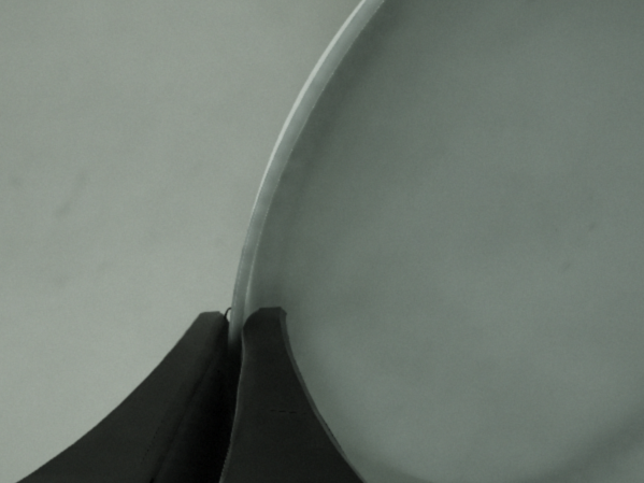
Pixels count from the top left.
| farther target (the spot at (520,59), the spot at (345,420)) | the spot at (345,420) |
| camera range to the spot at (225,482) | 3 in |
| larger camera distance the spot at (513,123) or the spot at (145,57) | the spot at (145,57) |
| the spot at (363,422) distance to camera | 6 in |
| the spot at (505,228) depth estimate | 6 in |
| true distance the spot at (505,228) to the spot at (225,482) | 4 in |
